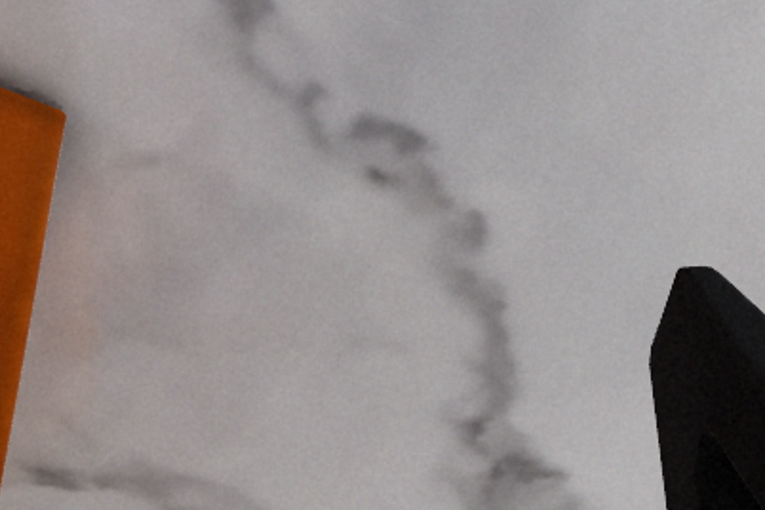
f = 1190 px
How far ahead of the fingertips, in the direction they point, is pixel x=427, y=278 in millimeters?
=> 118 millimetres
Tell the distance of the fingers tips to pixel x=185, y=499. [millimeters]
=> 250 millimetres
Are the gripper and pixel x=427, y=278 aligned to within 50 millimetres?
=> No
